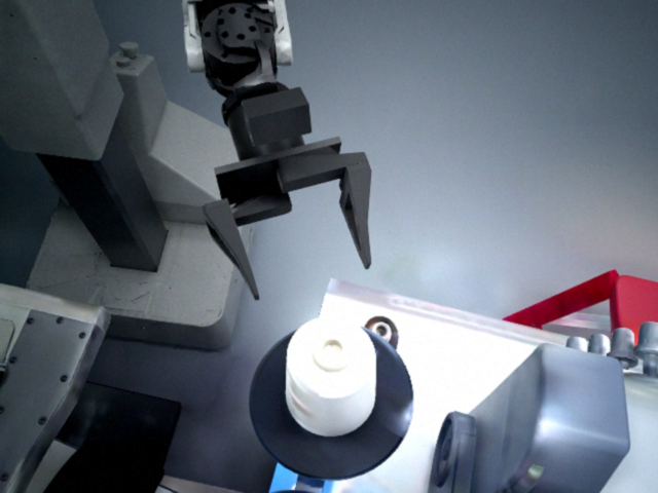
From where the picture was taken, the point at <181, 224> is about 1598 mm away.
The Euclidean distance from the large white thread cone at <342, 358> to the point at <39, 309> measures 572 mm.
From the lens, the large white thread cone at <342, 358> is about 403 mm away.
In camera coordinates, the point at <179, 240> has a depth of 1573 mm.
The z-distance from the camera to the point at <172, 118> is 1479 mm.
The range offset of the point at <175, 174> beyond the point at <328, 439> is 951 mm.
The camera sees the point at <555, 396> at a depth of 492 mm.
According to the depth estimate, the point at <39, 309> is 813 mm from the camera.
